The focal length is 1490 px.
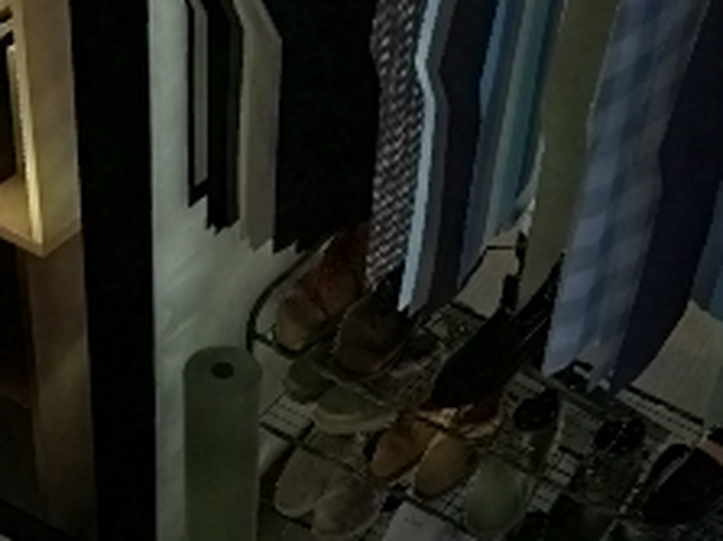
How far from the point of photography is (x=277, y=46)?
1982mm

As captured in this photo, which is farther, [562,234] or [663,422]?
[663,422]

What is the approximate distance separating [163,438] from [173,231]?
16.56 inches

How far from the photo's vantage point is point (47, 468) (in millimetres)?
2727

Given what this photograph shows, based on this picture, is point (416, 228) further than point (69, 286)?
No

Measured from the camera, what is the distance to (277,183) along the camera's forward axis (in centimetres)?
211.7

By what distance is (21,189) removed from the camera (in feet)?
8.14

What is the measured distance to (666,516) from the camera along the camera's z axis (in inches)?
92.04

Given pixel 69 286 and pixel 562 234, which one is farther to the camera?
pixel 69 286

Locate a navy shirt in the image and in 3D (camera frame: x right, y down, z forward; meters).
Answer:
(698, 179), at (0.420, -0.113, 1.852)

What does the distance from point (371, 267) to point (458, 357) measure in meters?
0.46

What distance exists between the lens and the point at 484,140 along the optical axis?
189.8cm

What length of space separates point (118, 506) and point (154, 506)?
9.3cm

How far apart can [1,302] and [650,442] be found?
54.36 inches

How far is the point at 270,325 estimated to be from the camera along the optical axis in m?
2.69

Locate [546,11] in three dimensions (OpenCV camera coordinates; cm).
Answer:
(24.3, -34.1, 197.1)

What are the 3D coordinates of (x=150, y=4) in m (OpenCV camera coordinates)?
(-0.272, -0.343, 1.962)

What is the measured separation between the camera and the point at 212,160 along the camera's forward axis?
2.16m
